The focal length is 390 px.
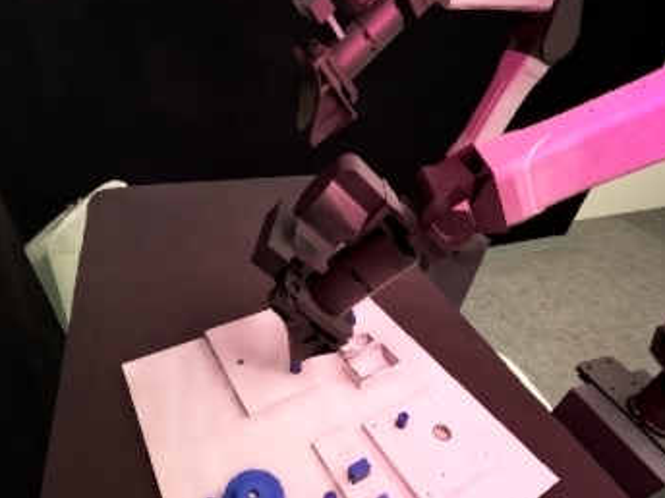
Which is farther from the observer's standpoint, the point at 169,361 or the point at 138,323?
the point at 138,323

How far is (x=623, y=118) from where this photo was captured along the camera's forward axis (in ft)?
0.97

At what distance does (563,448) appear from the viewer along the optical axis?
46.2 cm

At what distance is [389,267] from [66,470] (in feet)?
1.29

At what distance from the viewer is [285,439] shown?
1.372ft

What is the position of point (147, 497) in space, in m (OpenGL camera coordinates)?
(-0.188, -0.252, -0.352)

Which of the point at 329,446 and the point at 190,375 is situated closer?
the point at 329,446

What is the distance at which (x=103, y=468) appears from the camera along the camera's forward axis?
0.37m

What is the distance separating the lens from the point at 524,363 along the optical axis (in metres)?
1.74

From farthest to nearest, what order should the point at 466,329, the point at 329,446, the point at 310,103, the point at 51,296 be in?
1. the point at 51,296
2. the point at 310,103
3. the point at 466,329
4. the point at 329,446

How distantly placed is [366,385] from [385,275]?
7.78 inches

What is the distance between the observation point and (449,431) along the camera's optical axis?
0.45m

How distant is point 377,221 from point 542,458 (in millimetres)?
357

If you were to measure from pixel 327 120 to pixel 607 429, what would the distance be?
1.893ft

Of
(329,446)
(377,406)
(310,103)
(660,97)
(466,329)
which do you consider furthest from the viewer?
(310,103)

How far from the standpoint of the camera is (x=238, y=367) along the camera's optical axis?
18.84 inches

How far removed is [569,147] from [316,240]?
1.752ft

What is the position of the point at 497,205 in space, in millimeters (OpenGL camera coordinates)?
(128, 31, -322)

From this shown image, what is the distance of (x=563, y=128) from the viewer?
313mm

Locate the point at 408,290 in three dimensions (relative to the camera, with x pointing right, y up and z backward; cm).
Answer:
(13.1, -7.8, -69.0)

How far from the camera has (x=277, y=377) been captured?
47.3cm

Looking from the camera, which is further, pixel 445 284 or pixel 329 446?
pixel 445 284

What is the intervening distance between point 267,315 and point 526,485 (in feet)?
1.25
